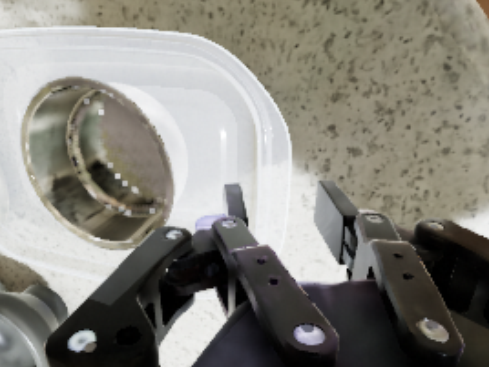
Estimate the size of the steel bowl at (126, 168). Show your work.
True span ≈ 11.2 cm
Opposite edges: (20, 120), (178, 199)
Span in the image = sqrt((178 - 20)^2 + (199 - 120)^2) = 177 px
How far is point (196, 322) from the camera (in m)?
0.32
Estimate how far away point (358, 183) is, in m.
0.23
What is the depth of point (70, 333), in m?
0.08
